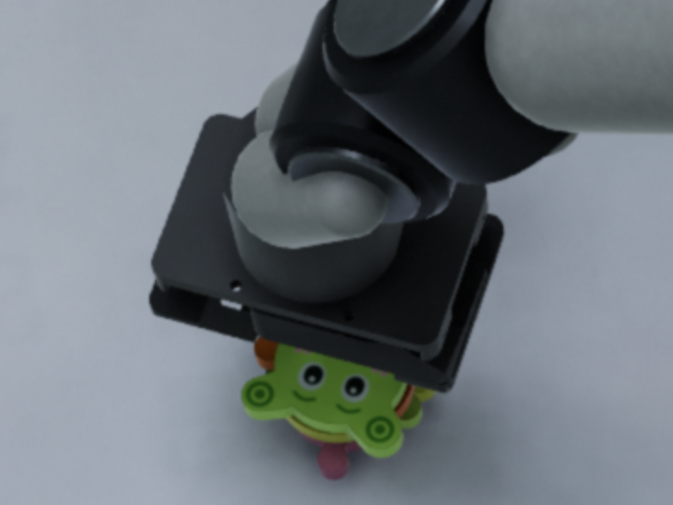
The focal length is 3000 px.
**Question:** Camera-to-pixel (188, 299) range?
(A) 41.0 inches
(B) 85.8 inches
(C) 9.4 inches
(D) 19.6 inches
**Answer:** A

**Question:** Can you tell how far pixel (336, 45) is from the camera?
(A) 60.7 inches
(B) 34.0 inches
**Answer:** B

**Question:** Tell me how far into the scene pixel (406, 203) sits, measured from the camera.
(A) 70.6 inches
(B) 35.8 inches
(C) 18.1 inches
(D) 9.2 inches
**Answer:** B

